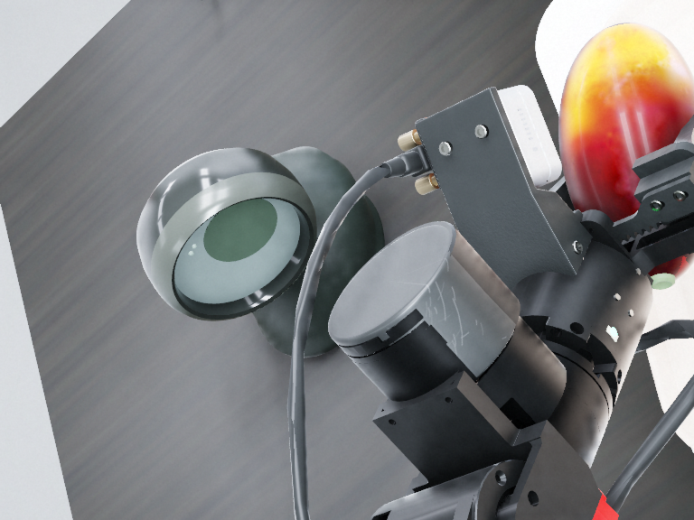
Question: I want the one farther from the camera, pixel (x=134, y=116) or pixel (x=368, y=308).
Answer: pixel (x=134, y=116)

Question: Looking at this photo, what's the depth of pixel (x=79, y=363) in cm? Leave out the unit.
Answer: 171

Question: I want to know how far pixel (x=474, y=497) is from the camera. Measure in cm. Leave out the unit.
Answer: 97

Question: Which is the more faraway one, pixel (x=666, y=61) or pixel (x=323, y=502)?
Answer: pixel (x=323, y=502)

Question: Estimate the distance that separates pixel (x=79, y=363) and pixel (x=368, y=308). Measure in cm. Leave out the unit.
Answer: 72

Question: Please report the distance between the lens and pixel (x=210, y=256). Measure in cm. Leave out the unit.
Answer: 145

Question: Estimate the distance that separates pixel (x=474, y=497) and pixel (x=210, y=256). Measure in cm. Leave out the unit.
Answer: 50

